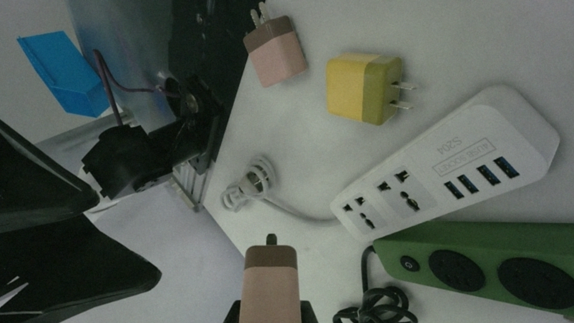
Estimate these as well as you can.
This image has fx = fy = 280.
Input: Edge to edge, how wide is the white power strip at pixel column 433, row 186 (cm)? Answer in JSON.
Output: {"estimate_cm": 5.1}
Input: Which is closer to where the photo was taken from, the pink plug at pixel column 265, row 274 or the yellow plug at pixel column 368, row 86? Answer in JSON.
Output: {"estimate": "pink plug"}
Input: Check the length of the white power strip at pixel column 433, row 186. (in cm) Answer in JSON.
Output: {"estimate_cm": 15.3}
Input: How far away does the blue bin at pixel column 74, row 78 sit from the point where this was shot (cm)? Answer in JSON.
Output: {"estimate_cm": 71.1}
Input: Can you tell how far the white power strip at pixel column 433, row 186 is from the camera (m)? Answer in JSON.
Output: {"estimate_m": 0.179}
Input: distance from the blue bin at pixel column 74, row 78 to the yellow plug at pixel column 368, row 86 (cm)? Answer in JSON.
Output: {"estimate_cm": 80.9}
